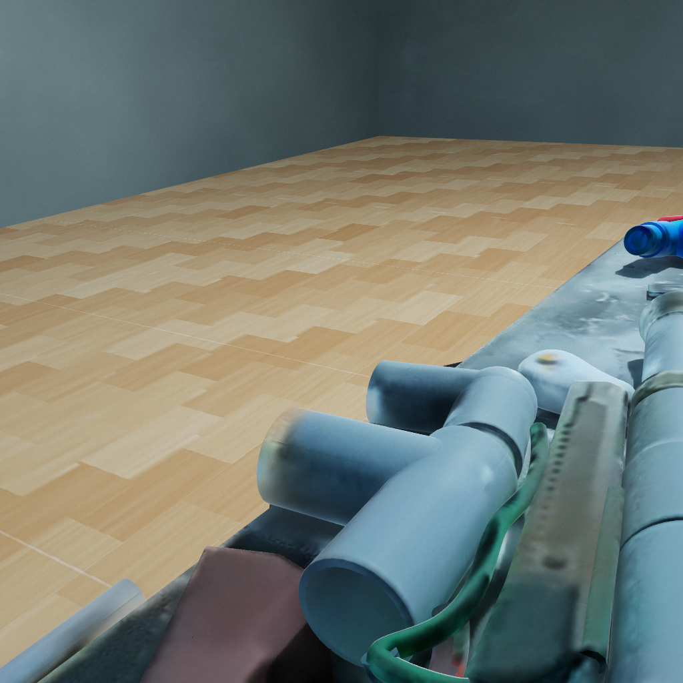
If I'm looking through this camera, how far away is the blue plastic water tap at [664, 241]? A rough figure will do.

41 centimetres

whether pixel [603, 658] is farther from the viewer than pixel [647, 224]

no

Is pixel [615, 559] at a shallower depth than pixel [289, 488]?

yes

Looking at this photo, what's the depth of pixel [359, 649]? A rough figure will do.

17 centimetres

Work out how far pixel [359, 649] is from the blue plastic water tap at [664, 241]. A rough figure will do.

33 centimetres

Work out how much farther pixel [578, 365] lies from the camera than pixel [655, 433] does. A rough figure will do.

7 centimetres

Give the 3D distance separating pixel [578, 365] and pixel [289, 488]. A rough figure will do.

13 centimetres

